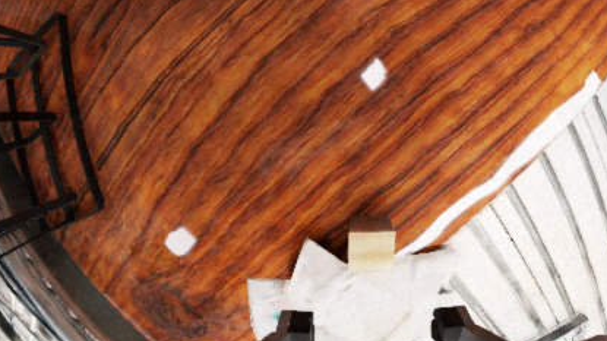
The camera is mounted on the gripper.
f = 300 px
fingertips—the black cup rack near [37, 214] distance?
The gap between the jaw tips and the black cup rack near [37, 214] is about 24.9 centimeters.
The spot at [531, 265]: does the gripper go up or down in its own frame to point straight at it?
To aim directly at the spot at [531, 265], the end effector must shift, in its own frame, down.
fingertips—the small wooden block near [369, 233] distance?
The gap between the jaw tips and the small wooden block near [369, 233] is about 6.3 centimeters.
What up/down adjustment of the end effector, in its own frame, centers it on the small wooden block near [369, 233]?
The gripper's vertical error to the small wooden block near [369, 233], expressed in its own frame, is 1.7 centimeters up.
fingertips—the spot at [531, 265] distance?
The gap between the jaw tips and the spot at [531, 265] is about 18.5 centimeters.
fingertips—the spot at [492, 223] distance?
The gap between the jaw tips and the spot at [492, 223] is about 13.8 centimeters.
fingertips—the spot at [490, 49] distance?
The gap between the jaw tips and the spot at [490, 49] is about 19.1 centimeters.
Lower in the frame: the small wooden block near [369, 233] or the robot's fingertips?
The robot's fingertips are lower in the frame.
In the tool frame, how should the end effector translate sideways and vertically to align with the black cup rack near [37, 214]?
The in-plane displacement from the gripper axis to the black cup rack near [37, 214] amounts to 24.6 centimeters left and 3.8 centimeters up.
